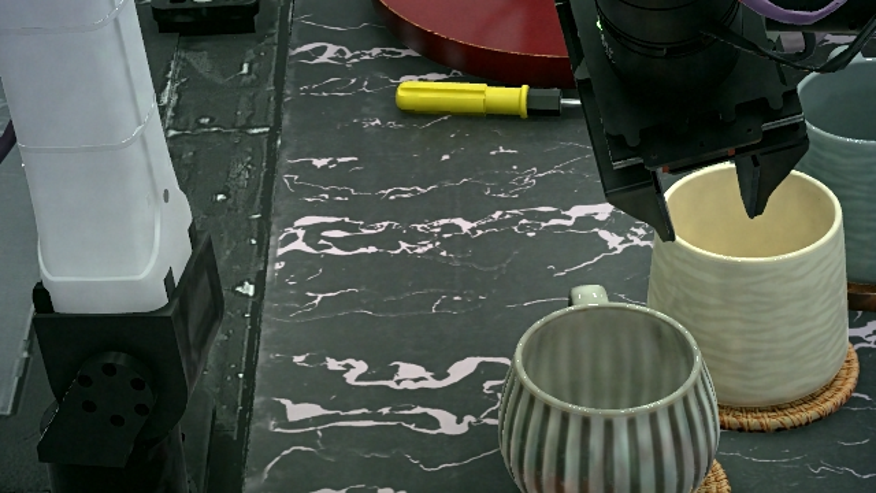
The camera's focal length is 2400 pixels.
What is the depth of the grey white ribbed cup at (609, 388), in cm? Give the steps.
Actual size ≈ 9.7 cm
Endpoints: (502, 388), (714, 388)
Size in pixels = 714 - 502 = 212 px
Depth = focal length · actual size / size in pixels = 2400 · 9.7 / 212 = 109.8 cm
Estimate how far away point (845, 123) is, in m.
1.32
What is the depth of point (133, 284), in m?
1.00
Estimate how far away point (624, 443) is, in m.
1.07
